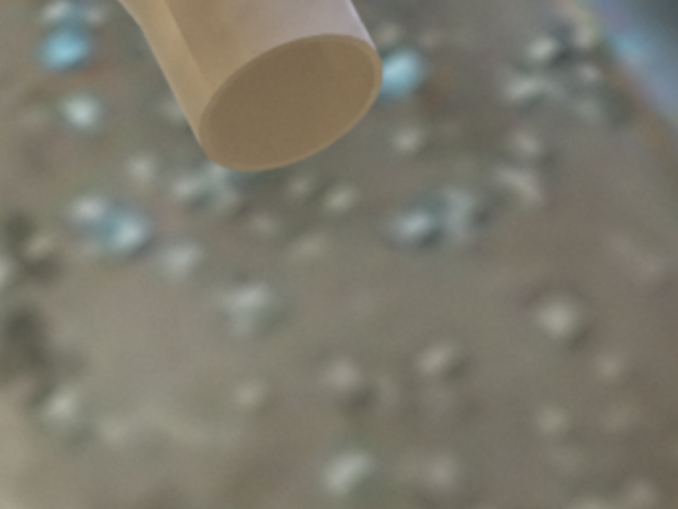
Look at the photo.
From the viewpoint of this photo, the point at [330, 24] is 150 millimetres away.
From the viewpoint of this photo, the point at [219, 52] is 149 millimetres away.
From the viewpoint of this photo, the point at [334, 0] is 153 millimetres away.
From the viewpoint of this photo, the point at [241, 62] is 147 millimetres away.
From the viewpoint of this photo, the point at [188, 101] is 154 millimetres away.
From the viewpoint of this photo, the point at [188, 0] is 153 millimetres away.
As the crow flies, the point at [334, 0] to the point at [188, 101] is 19 millimetres.
